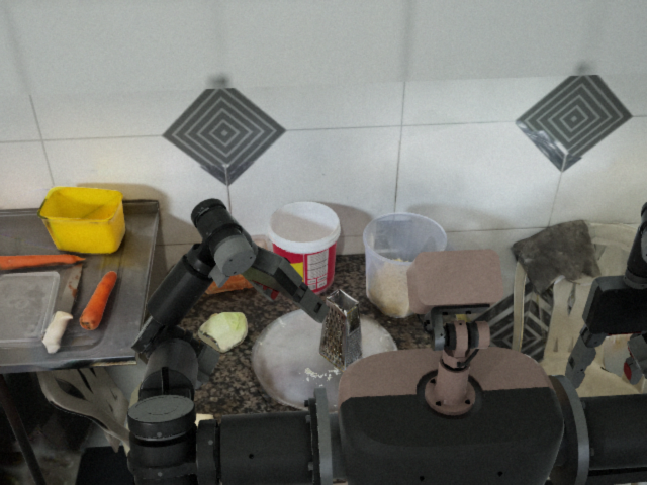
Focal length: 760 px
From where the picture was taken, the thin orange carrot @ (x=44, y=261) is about 1.79 metres away.
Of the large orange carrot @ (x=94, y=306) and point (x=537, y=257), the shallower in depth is the large orange carrot @ (x=94, y=306).
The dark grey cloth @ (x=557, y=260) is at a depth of 2.13 metres.
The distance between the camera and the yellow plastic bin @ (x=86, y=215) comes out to 1.90 metres.
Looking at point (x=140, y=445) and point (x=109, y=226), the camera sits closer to point (x=140, y=445).
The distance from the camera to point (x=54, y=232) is 1.80 metres.
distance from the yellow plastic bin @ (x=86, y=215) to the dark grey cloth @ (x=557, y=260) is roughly 1.28 metres
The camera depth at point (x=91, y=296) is 1.72 metres.
